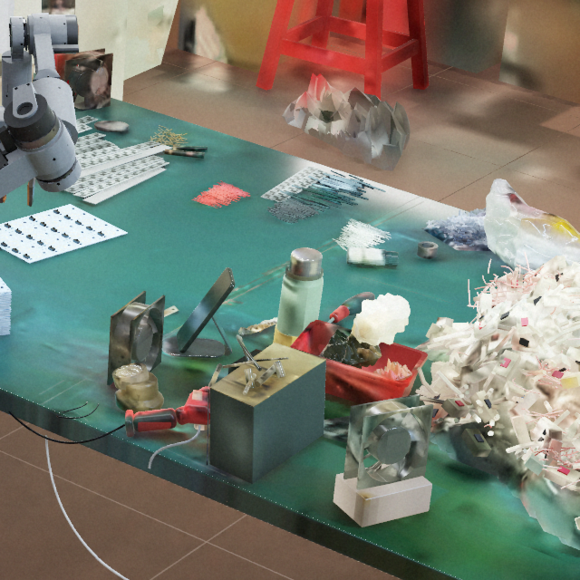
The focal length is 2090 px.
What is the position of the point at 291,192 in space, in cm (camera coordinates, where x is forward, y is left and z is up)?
(417.0, -0.3, 19.5)

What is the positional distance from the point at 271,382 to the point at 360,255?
2.588 feet

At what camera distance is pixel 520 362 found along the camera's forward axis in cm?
327.3

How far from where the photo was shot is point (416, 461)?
308.6 cm

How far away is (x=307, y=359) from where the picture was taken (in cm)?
320.8

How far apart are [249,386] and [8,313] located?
1.901 feet

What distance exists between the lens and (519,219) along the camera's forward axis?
156.06 inches

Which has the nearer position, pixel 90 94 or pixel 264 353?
pixel 264 353

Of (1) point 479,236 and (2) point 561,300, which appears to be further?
(1) point 479,236

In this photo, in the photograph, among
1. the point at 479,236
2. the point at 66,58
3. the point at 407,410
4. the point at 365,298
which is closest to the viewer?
the point at 407,410

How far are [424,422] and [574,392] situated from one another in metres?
0.280

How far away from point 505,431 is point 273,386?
37.7cm

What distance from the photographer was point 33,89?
115.31 inches

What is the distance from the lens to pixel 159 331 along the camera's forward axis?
344.0 centimetres

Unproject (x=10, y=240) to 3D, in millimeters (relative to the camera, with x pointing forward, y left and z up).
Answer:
(3849, 515, 91)

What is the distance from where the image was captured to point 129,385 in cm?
328.6

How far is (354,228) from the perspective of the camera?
4.028m
